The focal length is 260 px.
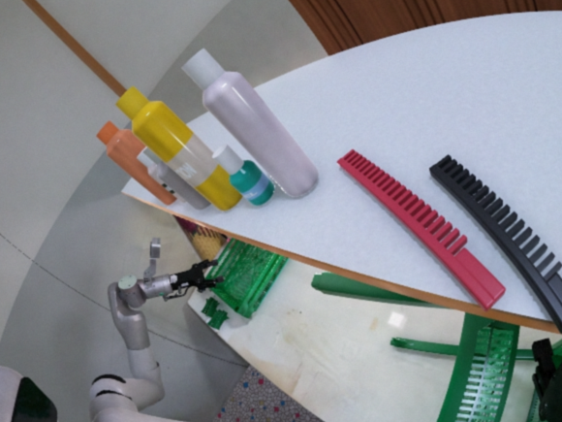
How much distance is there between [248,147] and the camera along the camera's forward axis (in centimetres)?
15.6

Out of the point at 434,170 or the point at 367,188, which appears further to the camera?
the point at 367,188

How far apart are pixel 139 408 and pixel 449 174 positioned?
2.183ft

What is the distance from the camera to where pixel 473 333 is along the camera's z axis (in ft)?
0.51

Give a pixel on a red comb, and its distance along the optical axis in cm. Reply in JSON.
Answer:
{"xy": [460, 264], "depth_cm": 8.4}

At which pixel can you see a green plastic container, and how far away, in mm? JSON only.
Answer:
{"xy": [261, 287], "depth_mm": 826}

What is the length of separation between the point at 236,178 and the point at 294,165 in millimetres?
47

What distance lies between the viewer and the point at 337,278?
276mm

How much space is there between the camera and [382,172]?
0.465ft

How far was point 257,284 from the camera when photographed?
813 millimetres

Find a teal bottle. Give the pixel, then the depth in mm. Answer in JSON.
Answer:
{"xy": [257, 194], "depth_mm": 197}

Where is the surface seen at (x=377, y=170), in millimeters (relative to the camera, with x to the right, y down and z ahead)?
(57, -24, 146)

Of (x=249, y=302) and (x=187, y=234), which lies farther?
(x=187, y=234)

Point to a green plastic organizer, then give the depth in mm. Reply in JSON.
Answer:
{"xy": [493, 345], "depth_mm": 146}

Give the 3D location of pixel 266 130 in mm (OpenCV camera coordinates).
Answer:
(-8, -47, 148)

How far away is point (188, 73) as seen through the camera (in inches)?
4.94

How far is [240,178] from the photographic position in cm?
18.7

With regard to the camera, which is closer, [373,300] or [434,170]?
[434,170]

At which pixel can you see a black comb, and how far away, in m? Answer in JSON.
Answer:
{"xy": [555, 286], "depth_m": 0.052}

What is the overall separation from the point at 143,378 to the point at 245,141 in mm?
755

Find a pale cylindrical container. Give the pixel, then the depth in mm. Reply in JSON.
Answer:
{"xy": [291, 166], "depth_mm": 164}

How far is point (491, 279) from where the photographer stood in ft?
0.24
